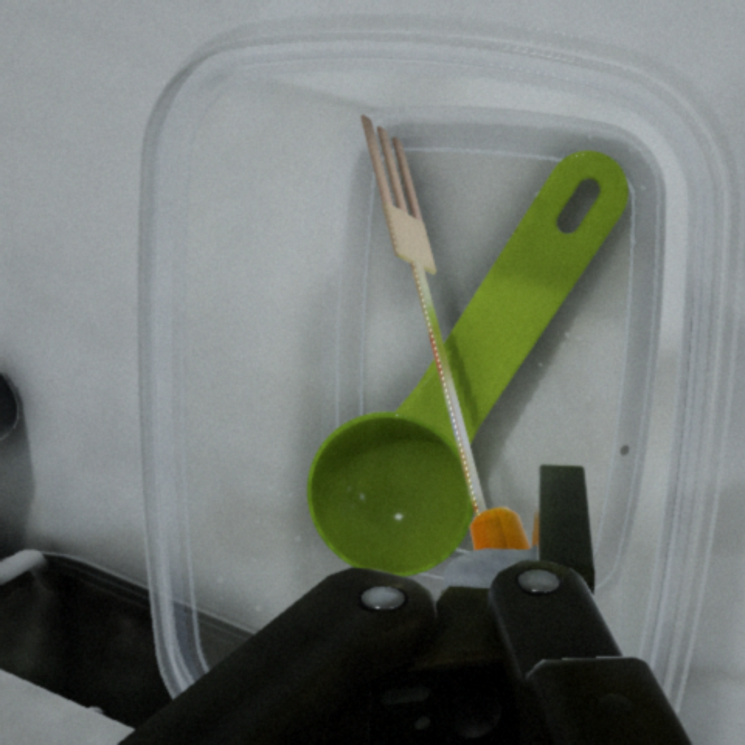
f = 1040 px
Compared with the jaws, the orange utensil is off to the left.
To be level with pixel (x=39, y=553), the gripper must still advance 10.0cm.
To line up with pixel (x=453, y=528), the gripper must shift left.
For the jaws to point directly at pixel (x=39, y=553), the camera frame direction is down.
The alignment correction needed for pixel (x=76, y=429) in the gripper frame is 15.2cm left and 2.9cm down.
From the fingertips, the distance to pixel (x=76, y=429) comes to 19.5cm.
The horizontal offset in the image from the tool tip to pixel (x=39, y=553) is 15.8cm left.
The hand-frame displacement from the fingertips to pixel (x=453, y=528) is 4.3cm left, 4.0cm down and 8.2cm forward.
